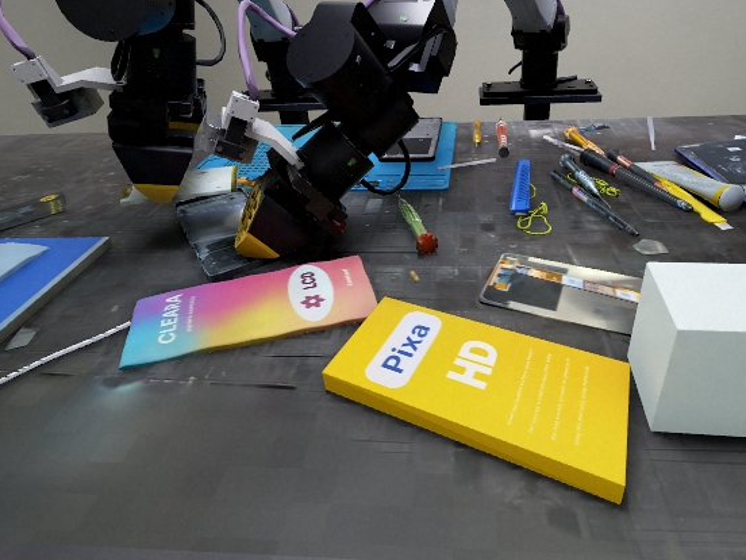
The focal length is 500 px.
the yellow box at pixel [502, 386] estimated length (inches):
7
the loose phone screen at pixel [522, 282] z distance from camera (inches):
16
